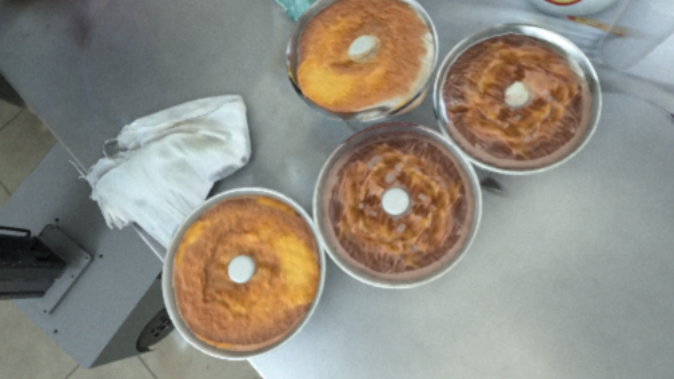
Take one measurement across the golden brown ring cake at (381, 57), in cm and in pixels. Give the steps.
Physical size ≈ 17.7 cm
Opposite edges: (297, 57), (433, 57)
Size in the image = 433 - 297 = 136 px
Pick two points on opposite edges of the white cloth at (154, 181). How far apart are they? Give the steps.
Physical size ≈ 23.8 cm
Opposite edges: (102, 214), (247, 124)
Size in the image = √((247 - 102)² + (214 - 124)²) = 171 px
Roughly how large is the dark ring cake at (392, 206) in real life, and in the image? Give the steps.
Physical size ≈ 18.0 cm
Opposite edges: (321, 206), (475, 206)
Size in the image = 475 - 321 = 154 px
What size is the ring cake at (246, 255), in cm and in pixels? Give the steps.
Physical size ≈ 18.0 cm
Opposite edges: (246, 194), (246, 350)
Size in the image = 350 - 194 = 156 px
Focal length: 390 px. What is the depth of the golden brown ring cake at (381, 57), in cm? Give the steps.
Distance = focal length · physical size / size in the image = 390 · 17.7 / 136 = 50.8 cm
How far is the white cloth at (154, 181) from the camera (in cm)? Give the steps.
Distance = focal length · physical size / size in the image = 390 · 23.8 / 171 = 54.3 cm
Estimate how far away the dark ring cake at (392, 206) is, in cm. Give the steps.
Distance = focal length · physical size / size in the image = 390 · 18.0 / 154 = 45.6 cm
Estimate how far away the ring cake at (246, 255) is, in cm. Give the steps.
Distance = focal length · physical size / size in the image = 390 · 18.0 / 156 = 45.0 cm
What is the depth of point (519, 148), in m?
0.455
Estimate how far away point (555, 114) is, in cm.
45.6
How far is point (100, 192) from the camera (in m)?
0.546
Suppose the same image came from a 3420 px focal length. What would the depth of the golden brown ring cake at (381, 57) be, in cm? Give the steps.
Distance = focal length · physical size / size in the image = 3420 · 17.7 / 136 = 445.1 cm
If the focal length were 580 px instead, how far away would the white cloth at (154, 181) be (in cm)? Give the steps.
Distance = focal length · physical size / size in the image = 580 · 23.8 / 171 = 80.7 cm
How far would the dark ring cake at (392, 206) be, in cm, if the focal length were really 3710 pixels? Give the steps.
Distance = focal length · physical size / size in the image = 3710 · 18.0 / 154 = 433.6 cm
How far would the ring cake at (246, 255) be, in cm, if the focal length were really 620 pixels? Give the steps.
Distance = focal length · physical size / size in the image = 620 · 18.0 / 156 = 71.5 cm
